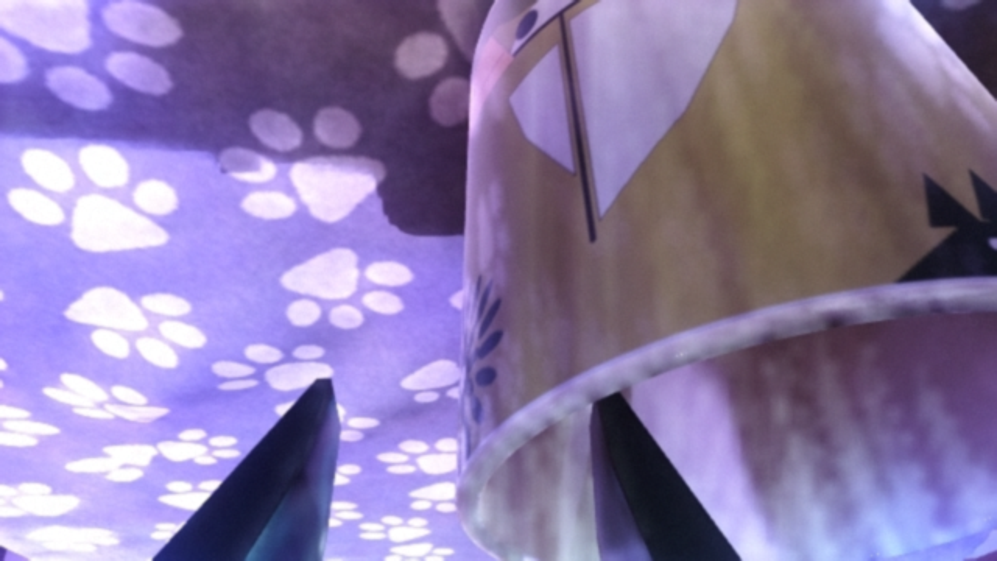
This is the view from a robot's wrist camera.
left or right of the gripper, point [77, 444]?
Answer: left
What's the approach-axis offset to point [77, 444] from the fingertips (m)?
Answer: 0.098 metres
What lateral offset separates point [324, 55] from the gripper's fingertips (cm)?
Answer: 2.7 centimetres to the left
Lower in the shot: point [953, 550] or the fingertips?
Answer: point [953, 550]
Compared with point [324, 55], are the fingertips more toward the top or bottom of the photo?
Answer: bottom
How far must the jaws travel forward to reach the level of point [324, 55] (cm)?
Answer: 6.6 centimetres
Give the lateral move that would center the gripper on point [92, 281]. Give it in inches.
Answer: 3.8 inches to the left
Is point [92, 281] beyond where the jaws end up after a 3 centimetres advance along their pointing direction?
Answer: yep
